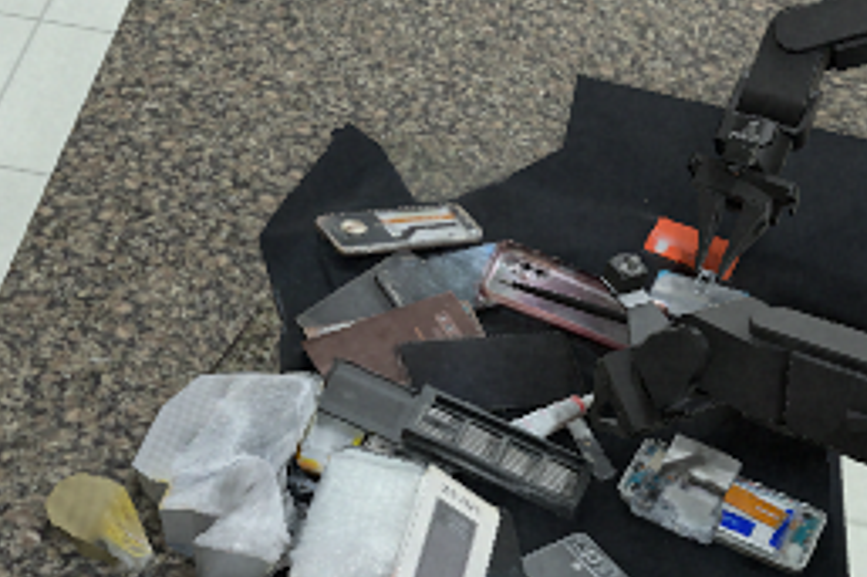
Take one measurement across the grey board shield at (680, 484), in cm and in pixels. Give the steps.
Actual size ≈ 6.6 cm
Opposite edges: (648, 469), (721, 503)
Size in pixels = √((721 − 648)² + (503 − 469)²) = 81 px
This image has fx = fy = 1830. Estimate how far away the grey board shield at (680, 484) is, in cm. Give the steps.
Distance = focal length × actual size ÷ size in pixels = 1830 × 6.6 ÷ 81 = 149.1 cm
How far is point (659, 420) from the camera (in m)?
1.450
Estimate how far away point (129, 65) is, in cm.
195.6
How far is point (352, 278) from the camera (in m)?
1.709
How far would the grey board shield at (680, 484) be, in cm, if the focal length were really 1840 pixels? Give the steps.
Distance = focal length × actual size ÷ size in pixels = 1840 × 6.6 ÷ 81 = 149.9 cm
